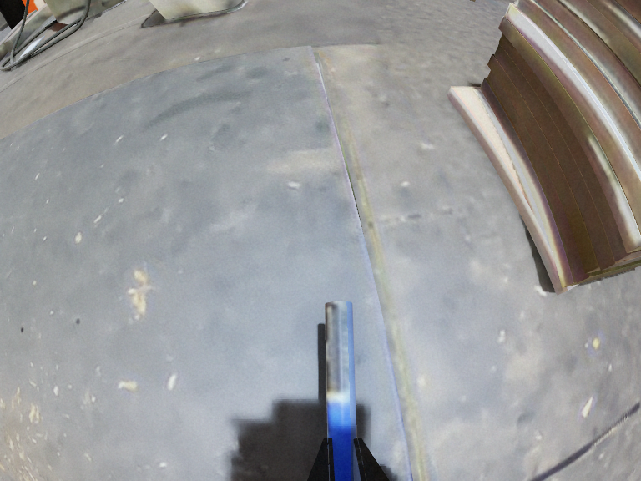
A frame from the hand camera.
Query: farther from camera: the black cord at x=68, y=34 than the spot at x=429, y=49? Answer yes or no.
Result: yes
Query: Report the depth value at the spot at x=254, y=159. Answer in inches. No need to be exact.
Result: 7in
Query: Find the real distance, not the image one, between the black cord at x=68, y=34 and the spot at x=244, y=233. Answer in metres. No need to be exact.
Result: 0.51m
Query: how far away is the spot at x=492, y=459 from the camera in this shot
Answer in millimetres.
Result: 121mm
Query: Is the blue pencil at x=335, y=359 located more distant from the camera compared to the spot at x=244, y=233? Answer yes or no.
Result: no
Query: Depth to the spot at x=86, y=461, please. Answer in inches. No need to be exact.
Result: 4in
